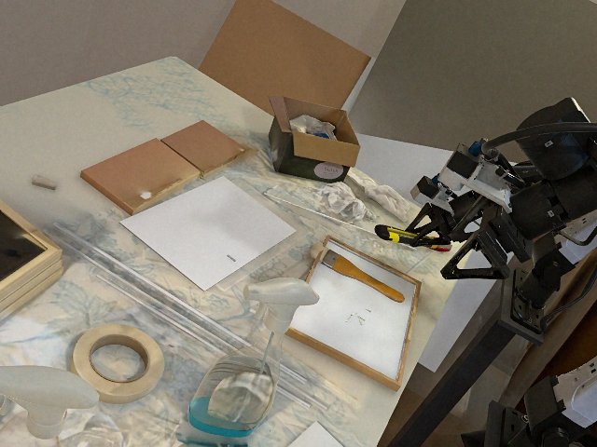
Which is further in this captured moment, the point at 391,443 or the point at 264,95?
the point at 264,95

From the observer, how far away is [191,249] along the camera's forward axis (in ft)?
3.611

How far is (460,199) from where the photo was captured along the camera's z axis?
1256 mm

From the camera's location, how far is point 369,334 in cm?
109.5

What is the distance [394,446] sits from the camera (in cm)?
165.0

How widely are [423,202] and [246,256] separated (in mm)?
360

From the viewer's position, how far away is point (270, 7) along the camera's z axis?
2.144 metres

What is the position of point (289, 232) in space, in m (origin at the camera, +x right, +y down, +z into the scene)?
(-0.017, 0.017, 1.252)

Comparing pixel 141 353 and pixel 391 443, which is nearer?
pixel 141 353

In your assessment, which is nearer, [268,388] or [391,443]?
[268,388]

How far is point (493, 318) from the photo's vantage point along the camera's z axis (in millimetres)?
1409

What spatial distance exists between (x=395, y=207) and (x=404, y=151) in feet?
2.132

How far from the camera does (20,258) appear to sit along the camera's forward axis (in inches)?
34.39

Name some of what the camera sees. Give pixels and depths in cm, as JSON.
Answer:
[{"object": "cardboard box", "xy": [303, 153], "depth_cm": 138.0}, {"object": "white rectangular sheet", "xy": [187, 238], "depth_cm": 111.7}, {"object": "reddish-brown slab", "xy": [117, 175], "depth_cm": 116.2}, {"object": "wooden framed white board", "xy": [394, 384], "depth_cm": 101.4}, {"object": "spray bottle", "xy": [241, 398], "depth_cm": 78.9}, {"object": "crumpled white tissue", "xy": [348, 210], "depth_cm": 136.5}]

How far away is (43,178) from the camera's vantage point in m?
1.091

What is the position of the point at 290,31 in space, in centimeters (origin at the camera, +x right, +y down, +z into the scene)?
(-2.7, -64.6, 213.3)

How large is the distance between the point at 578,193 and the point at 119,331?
0.615 m

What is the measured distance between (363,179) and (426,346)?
812 mm
